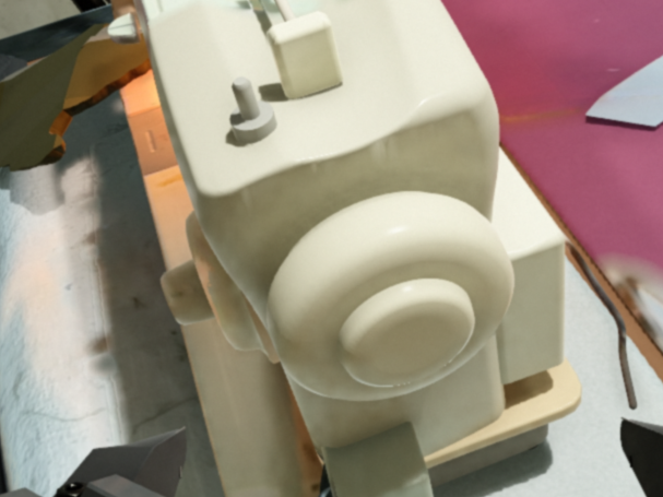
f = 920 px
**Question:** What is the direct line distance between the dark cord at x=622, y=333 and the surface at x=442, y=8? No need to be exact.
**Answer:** About 10 inches apart.

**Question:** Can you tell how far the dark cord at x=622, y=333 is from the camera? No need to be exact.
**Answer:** Somewhere near 20 inches.

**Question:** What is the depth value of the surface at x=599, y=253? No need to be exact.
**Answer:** Around 23 inches.

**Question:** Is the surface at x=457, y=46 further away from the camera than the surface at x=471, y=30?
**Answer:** No

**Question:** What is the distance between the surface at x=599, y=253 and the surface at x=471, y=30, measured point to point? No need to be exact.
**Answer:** They're about 11 inches apart.

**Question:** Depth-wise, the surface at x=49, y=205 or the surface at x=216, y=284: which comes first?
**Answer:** The surface at x=216, y=284.

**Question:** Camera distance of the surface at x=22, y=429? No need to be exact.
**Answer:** Depth: 22 inches.

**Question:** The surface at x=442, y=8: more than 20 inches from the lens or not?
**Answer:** No

